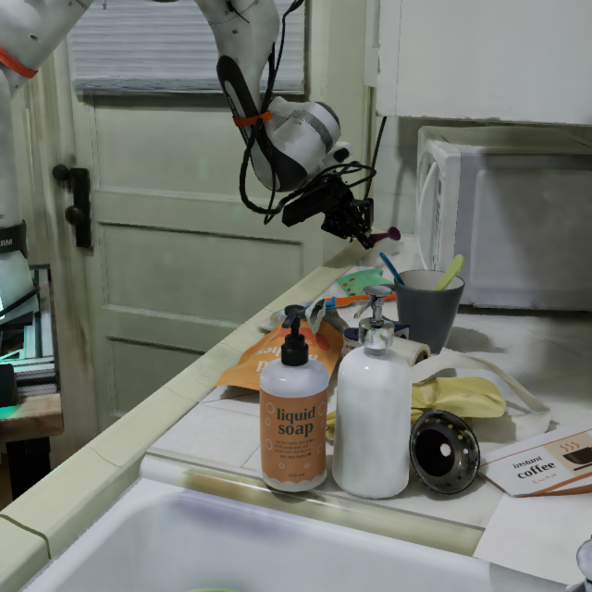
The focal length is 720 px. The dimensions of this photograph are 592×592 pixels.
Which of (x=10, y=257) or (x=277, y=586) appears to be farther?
(x=10, y=257)

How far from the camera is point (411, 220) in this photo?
169.2 centimetres

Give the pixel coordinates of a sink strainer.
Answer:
[445, 457]

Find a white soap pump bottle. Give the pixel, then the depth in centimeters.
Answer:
[369,378], 65.4 centimeters

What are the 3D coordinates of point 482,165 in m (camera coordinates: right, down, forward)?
(0.283, -0.198, 1.095)

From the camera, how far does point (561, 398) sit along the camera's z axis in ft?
2.943

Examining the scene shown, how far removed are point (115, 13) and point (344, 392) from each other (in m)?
1.571

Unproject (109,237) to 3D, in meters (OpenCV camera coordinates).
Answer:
(-0.564, -0.178, 2.184)

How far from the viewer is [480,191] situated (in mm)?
1106

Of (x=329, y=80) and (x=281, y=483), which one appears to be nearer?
(x=281, y=483)

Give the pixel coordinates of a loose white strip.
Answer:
(509, 428)

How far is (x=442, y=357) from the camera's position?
85.1cm

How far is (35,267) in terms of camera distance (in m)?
1.371

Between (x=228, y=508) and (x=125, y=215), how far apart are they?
1544mm

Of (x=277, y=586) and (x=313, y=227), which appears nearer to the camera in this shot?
(x=277, y=586)

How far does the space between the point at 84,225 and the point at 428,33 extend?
1.646m

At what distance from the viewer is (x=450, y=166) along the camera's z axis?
1.099 m

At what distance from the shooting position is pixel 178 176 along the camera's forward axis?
6.690 ft

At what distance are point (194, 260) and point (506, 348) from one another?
1.229 m

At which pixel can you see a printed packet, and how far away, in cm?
(563,449), 74.2 cm

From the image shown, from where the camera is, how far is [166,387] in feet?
2.899
